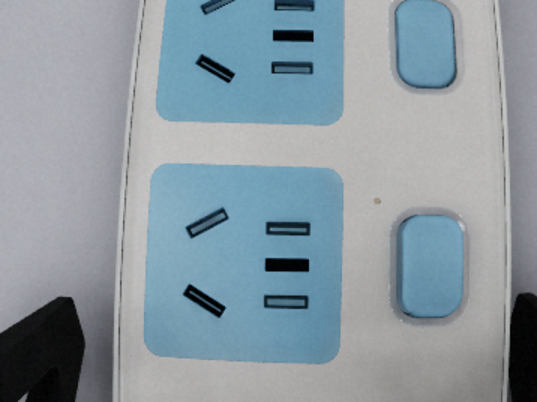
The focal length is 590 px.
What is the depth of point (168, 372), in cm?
9.7
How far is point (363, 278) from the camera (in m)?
0.101
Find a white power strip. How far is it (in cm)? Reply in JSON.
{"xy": [251, 330], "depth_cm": 9.9}
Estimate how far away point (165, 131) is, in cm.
10.5
